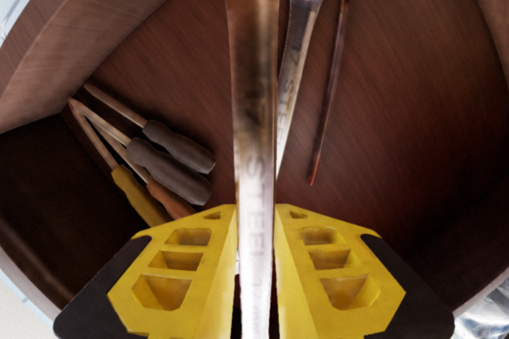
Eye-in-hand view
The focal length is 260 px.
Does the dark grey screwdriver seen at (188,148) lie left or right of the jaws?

left

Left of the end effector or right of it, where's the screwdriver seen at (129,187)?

left

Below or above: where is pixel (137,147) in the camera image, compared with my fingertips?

above

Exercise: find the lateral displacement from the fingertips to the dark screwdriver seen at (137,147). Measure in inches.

left by 3.0 in

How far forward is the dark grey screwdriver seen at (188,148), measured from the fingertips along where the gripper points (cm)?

approx. 7.5 cm

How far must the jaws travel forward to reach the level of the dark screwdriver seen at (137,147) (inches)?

approx. 2.8 in

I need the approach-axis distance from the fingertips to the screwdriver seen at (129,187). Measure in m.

approx. 0.068 m

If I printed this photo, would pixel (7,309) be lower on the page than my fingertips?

yes

